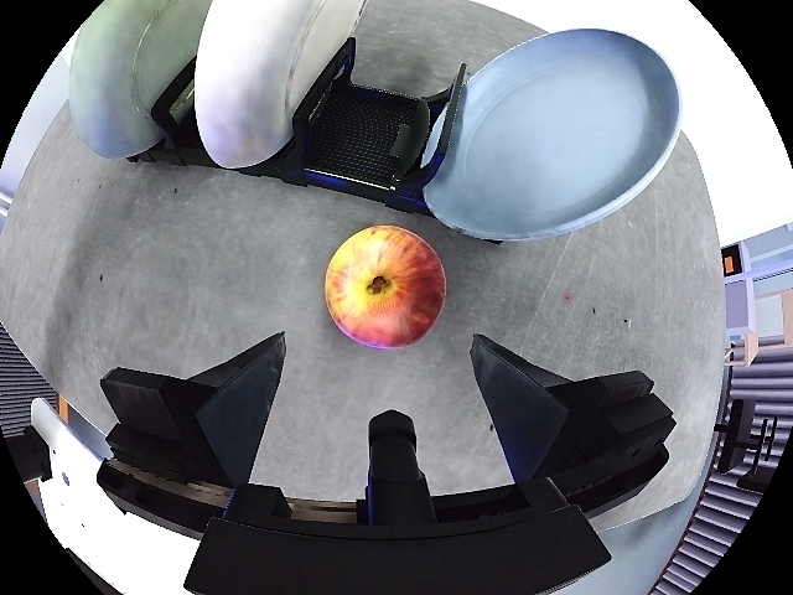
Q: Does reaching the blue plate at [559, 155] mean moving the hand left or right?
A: right
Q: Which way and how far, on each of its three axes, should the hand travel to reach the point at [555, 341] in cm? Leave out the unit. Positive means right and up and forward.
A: [15.0, -4.6, 6.1]
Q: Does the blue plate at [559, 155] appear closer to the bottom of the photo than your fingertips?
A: no
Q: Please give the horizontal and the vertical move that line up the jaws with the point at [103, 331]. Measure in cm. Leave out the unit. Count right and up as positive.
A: [-26.8, -2.3]
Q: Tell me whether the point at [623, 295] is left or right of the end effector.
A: right
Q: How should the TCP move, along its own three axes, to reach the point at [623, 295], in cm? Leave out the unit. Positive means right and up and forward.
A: [25.5, -1.6, 8.4]
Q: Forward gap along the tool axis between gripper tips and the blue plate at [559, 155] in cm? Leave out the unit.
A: 3.7
